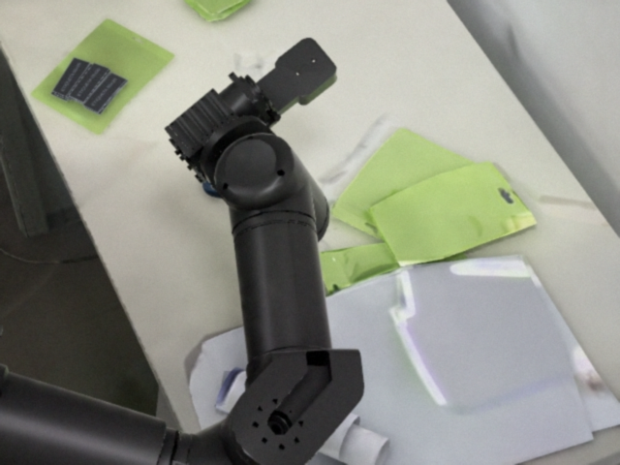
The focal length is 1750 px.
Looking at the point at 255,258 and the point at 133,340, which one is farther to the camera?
the point at 133,340

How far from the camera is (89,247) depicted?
296.6 centimetres

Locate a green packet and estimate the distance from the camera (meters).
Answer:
[82,86], 2.107 meters

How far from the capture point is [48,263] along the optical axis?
2.940m

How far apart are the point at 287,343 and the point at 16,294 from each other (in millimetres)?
1498

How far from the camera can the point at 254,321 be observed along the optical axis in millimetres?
1510

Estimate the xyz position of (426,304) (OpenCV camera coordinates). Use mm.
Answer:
(127, 78, 1898)

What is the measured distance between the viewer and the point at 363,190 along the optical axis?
2003 millimetres

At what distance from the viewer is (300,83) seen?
1.681 metres

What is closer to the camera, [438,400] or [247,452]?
[247,452]

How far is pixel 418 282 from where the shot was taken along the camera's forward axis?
75.35 inches

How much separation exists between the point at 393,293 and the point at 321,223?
30.2 centimetres

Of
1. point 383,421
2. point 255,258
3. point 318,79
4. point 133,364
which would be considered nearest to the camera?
point 255,258

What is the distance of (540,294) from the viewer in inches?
75.30

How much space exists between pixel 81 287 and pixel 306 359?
149.8 centimetres

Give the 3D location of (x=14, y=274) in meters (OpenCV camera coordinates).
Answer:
(-0.497, 0.071, 2.935)

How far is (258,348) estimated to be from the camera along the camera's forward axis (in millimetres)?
1499

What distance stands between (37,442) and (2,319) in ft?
4.999
